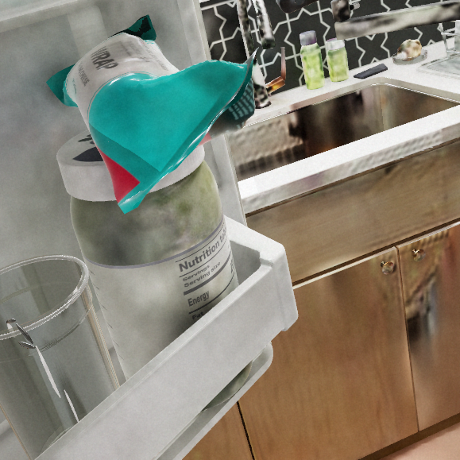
How long is the green bottle at [313, 78] at its longest point? ~0.6ft
Ignore everything else; how wide is the green bottle at [313, 78]? ~0.2ft
How far is the green bottle at [313, 78] from where the picture was taken? ~5.7ft
